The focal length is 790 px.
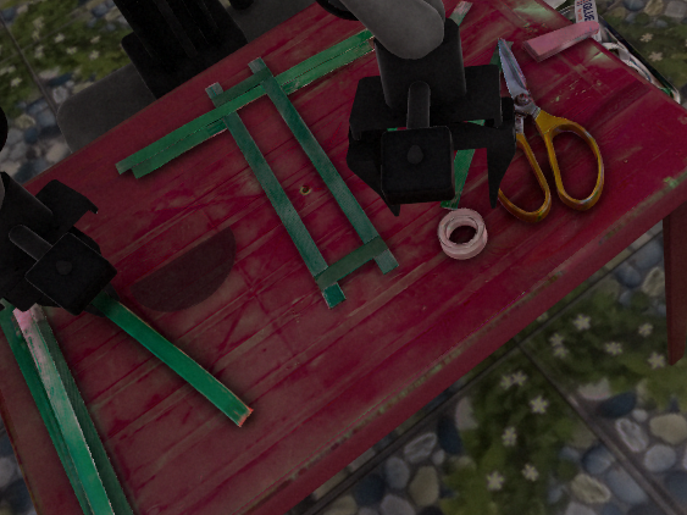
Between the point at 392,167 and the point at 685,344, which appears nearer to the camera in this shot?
the point at 392,167

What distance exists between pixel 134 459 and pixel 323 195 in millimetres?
262

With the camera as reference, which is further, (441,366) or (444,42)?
(441,366)

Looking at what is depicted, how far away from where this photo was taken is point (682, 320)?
3.021ft

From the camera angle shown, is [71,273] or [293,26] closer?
[71,273]

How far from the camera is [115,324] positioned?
2.334ft

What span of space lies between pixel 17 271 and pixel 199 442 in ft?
0.61

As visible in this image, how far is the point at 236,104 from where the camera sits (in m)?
0.80

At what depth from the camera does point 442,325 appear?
625mm

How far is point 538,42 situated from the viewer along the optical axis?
28.58 inches

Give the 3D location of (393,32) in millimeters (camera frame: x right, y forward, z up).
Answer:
(30, 469, 137)

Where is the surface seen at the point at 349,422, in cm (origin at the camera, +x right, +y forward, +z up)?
(0.6, 60.9, -12.3)

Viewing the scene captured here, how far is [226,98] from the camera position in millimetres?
805

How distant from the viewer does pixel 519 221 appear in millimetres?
650

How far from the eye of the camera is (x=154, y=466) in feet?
2.09

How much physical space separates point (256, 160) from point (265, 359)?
0.20 metres

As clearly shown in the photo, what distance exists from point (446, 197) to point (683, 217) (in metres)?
0.36
